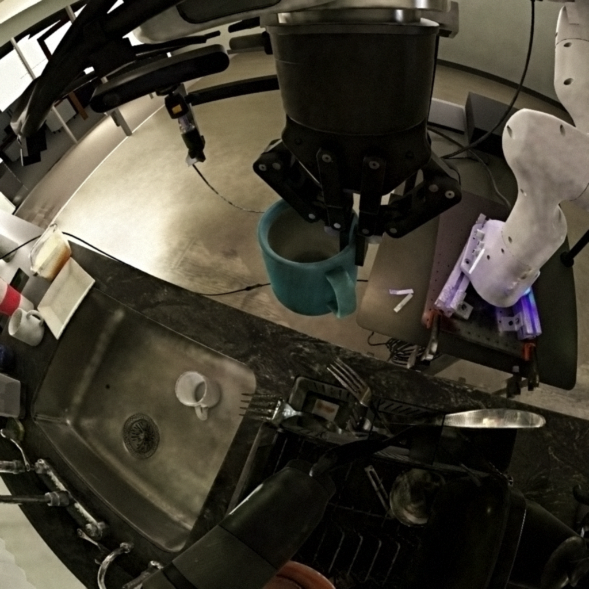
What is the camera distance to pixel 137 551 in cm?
32.2

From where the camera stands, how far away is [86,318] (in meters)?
0.63

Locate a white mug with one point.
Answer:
(35, 331)

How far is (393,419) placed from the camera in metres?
0.32

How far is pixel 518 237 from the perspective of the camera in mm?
375

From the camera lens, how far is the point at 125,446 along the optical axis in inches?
22.17

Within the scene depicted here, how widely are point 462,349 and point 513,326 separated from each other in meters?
0.14

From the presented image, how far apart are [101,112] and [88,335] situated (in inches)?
24.43

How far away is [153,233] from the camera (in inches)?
73.38

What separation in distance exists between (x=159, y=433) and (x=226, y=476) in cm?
28.3

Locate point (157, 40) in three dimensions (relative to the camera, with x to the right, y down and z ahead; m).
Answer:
(-0.037, -0.068, 0.050)

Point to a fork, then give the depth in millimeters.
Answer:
(284, 407), 277 millimeters

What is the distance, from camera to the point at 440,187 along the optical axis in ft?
0.44

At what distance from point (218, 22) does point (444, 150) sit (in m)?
1.03

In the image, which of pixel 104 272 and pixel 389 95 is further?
pixel 104 272

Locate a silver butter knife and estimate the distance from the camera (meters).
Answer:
(494, 416), 0.201 meters

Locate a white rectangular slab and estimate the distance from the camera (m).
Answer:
(73, 291), 0.602 m

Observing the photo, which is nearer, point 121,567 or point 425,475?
point 425,475

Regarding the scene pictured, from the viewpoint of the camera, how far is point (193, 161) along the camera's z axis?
372 mm

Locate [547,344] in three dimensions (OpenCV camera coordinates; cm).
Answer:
(61.2, 12.2, 49.8)

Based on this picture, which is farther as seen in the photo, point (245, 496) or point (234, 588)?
point (245, 496)
